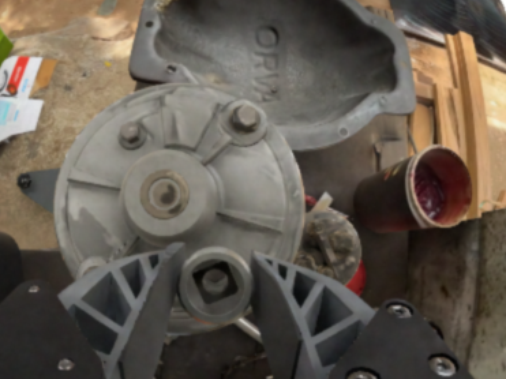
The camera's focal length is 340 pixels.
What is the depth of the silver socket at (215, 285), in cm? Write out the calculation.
True size ≈ 2.3 cm
Opposite edges: (176, 285), (255, 285)
Size in pixels = 255 - 176 = 79 px
Depth = focal length * true size / size in pixels = 340 * 2.3 / 79 = 9.9 cm
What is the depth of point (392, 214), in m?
0.44
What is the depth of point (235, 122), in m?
0.16
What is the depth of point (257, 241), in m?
0.16
